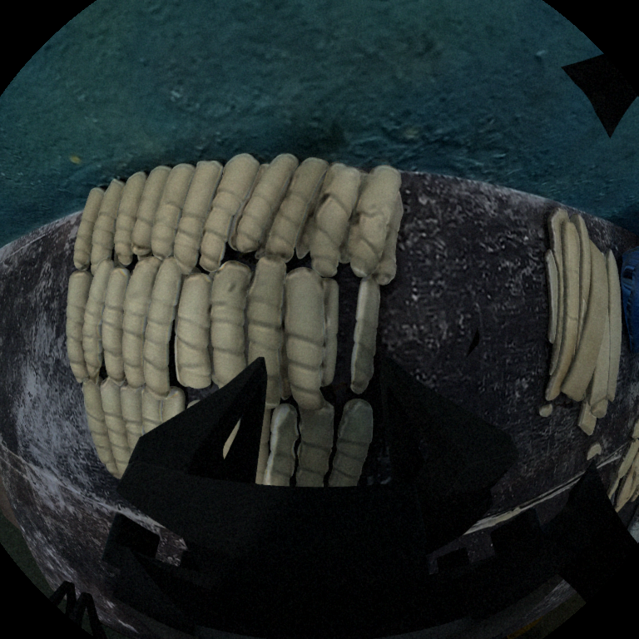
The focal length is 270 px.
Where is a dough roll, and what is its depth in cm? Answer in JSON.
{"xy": [304, 302], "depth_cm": 16.1}
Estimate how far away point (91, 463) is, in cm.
17.8
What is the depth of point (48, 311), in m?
0.197
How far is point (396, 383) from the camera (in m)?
0.102
